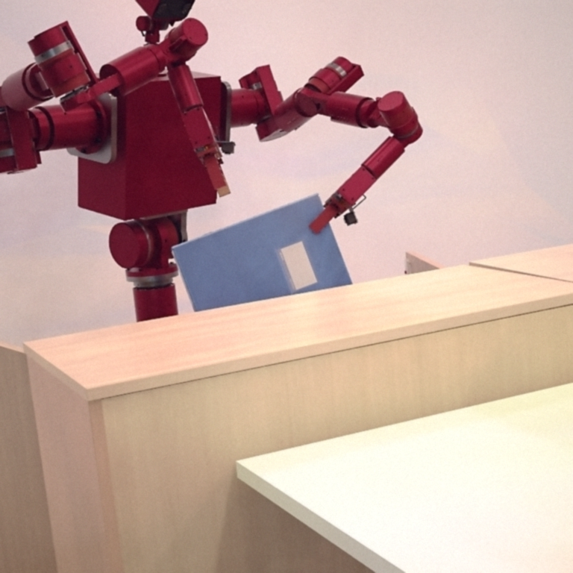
The z-distance from the camera to point [122, 171] is 2.5 m.
The estimated distance from point [519, 259] to point [134, 64] is 0.8 m.
Point [287, 493] has a depth from the camera of 1.5 m.
Point [414, 116] has a depth from the camera of 2.3 m.
Point [122, 171] and point [268, 462] sit about 1.0 m from each other.
Point [171, 317] lies at a distance from point [414, 116] of about 0.7 m.
The camera sees point [171, 317] at a depth of 2.0 m.
